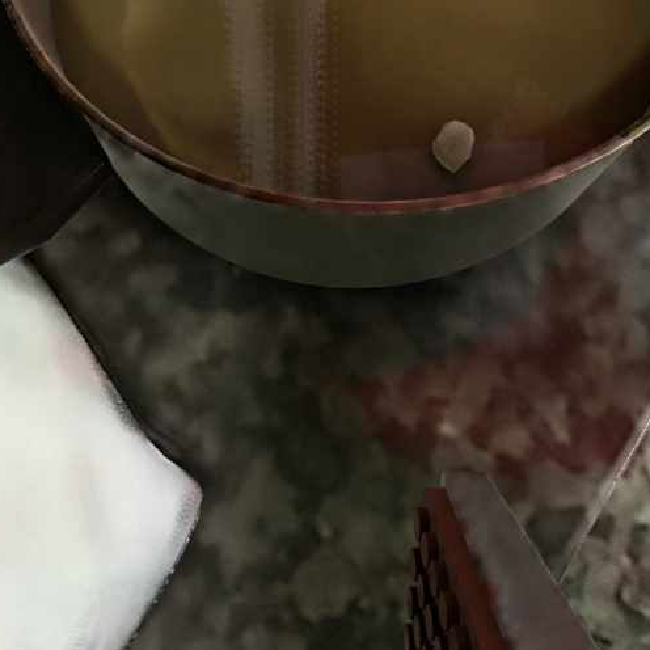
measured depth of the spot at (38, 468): 21.8 centimetres
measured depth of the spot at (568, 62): 23.7 centimetres
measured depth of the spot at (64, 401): 23.1 centimetres
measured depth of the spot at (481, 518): 7.5 centimetres
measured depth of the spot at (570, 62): 23.7 centimetres
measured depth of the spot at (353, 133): 22.8 centimetres
